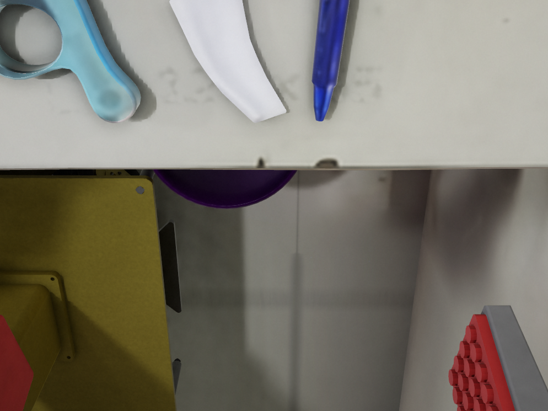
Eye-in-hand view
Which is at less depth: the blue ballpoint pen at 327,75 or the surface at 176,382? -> the blue ballpoint pen at 327,75
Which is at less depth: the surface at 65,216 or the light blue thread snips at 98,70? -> the light blue thread snips at 98,70
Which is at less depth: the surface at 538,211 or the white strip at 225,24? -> the white strip at 225,24
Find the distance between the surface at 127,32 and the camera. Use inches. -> 10.6 in
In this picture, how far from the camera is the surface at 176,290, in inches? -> 44.7 in
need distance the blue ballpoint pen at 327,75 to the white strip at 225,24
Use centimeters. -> 4.9 cm
